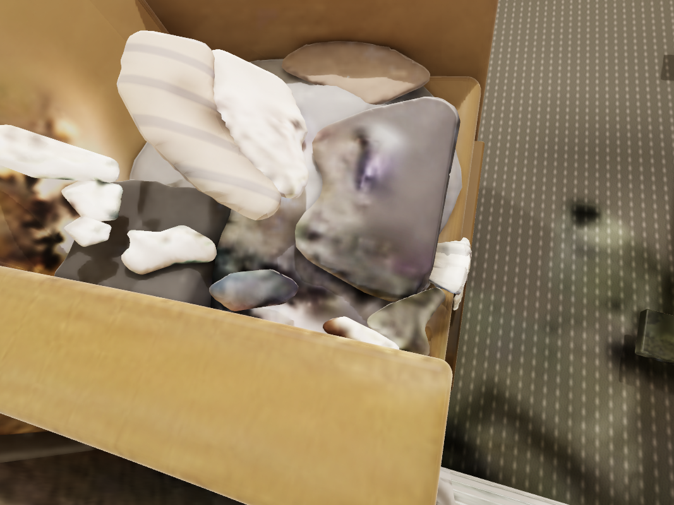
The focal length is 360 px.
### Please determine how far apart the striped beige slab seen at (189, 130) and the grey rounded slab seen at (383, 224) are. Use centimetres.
23.9

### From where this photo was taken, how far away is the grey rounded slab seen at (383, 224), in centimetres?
44.3

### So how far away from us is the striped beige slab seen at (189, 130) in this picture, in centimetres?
39.3

